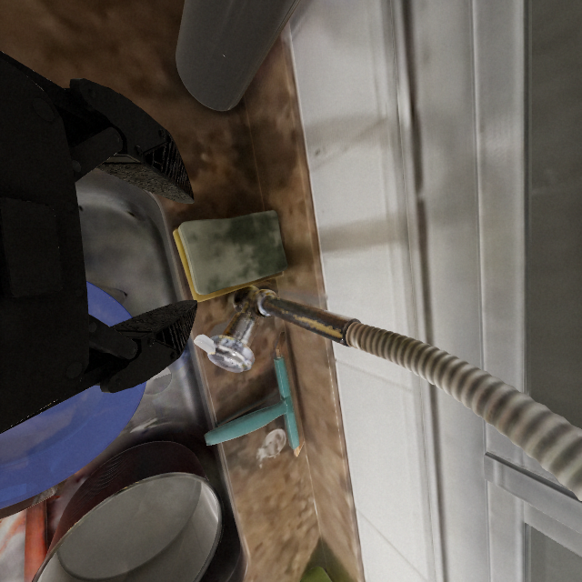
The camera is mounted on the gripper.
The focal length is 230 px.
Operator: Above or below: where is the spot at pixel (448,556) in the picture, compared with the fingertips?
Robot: below
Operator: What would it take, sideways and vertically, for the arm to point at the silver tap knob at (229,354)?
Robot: 2 centimeters to the right and 9 centimeters down
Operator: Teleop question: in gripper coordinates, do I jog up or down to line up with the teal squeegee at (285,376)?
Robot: down
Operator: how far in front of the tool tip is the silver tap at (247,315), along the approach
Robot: 4 centimeters
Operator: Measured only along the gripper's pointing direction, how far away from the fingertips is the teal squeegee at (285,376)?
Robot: 8 centimeters
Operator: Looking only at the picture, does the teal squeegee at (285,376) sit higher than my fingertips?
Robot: no
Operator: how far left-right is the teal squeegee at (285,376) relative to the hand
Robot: 7 centimeters to the right
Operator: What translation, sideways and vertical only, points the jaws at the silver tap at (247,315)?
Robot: 3 centimeters to the right and 6 centimeters down
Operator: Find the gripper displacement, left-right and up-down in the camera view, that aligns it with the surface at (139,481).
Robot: 10 centimeters to the left and 26 centimeters down
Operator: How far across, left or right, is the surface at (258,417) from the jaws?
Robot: 4 centimeters to the right
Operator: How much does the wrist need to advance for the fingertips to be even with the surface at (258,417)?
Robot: 6 centimeters
